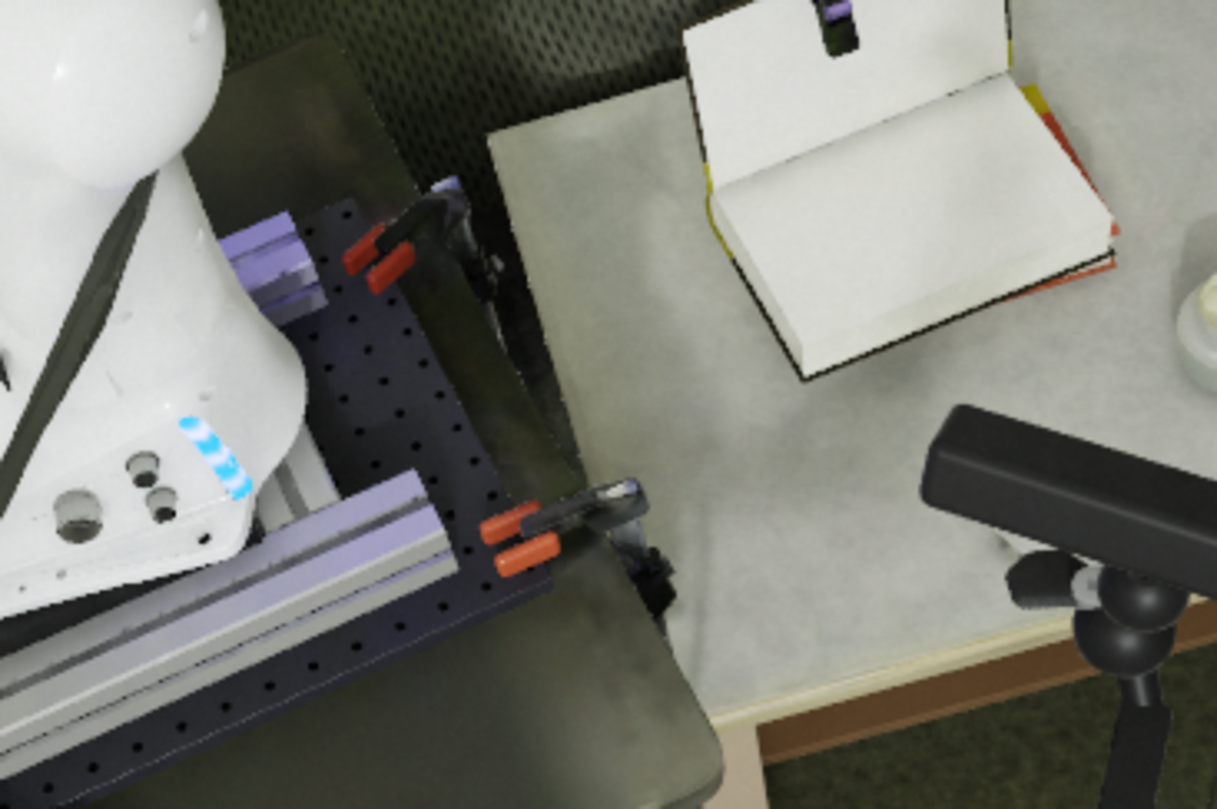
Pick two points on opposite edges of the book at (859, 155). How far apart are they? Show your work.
True size: about 24.5 cm
Edge pixels: (706, 217), (1020, 92)
Apparent size = sqrt((1020 - 706)^2 + (217 - 92)^2) = 338 px
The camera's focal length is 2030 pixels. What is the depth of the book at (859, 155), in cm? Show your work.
Distance = focal length * true size / apparent size = 2030 * 24.5 / 338 = 147.1 cm
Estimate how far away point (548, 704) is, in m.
1.06
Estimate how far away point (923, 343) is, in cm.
148.1
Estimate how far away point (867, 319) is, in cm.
140.2
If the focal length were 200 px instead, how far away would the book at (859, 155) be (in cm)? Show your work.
Distance = focal length * true size / apparent size = 200 * 24.5 / 338 = 14.5 cm
